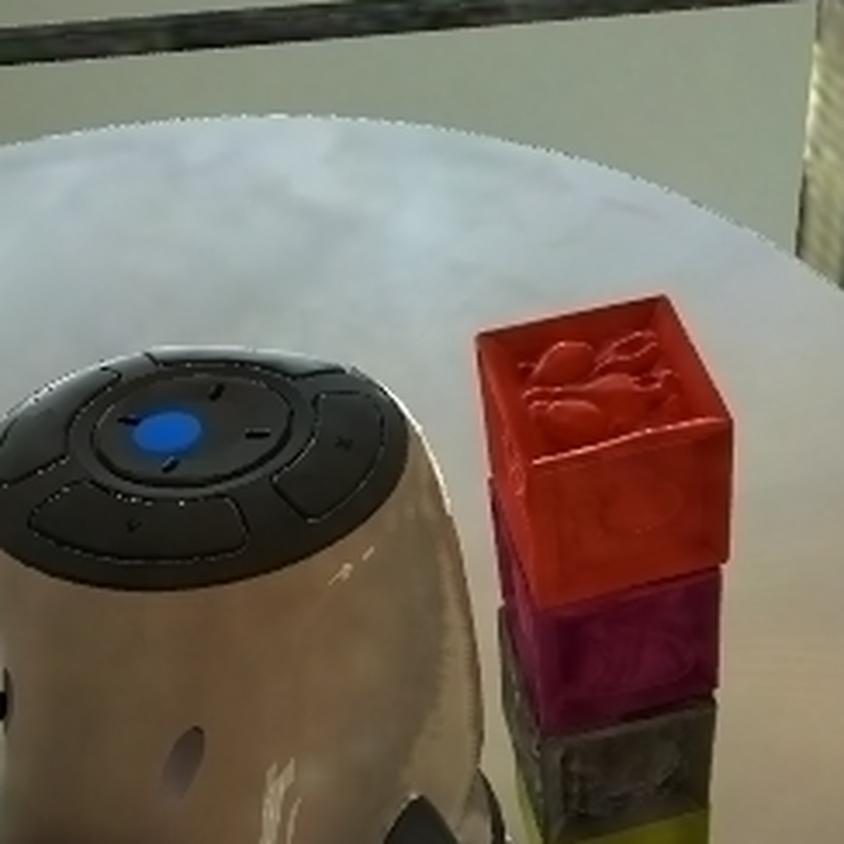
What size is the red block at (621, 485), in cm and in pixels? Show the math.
Physical size ≈ 7.5 cm
Opposite edges: (578, 311), (646, 584)
Apparent size = √((646 - 578)² + (584 - 311)²) = 281 px
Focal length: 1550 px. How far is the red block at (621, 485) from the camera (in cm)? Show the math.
Distance from the camera = focal length × physical size / apparent size = 1550 × 7.5 / 281 = 41.4 cm
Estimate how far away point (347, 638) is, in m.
0.232
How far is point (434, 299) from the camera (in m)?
0.932
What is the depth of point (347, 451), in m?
0.244
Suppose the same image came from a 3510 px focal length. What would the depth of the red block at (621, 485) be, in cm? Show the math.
Distance from the camera = focal length × physical size / apparent size = 3510 × 7.5 / 281 = 93.7 cm
